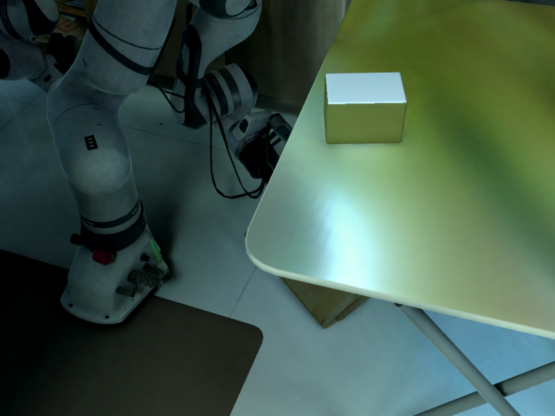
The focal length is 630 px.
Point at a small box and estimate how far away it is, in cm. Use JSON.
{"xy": [384, 106], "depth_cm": 79.1}
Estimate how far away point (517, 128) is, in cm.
85.1
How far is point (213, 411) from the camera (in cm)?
108.2
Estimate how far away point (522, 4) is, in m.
1.075
